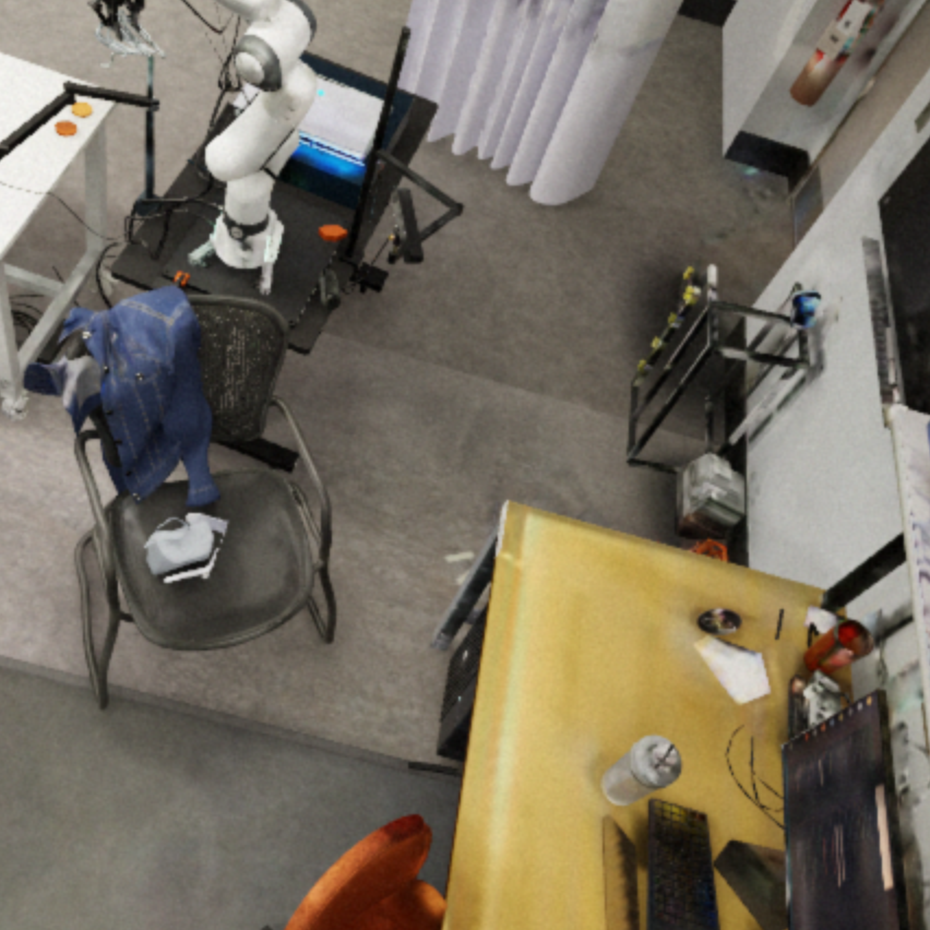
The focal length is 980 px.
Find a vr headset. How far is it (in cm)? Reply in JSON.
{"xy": [182, 542], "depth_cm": 242.5}
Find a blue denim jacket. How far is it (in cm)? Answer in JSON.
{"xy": [147, 394], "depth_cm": 226.4}
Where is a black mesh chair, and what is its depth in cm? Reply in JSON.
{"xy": [282, 577], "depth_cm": 253.5}
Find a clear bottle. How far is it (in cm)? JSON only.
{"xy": [625, 784], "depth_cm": 197.9}
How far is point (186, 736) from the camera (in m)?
2.74
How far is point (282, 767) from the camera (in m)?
2.75
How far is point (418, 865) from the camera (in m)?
1.88
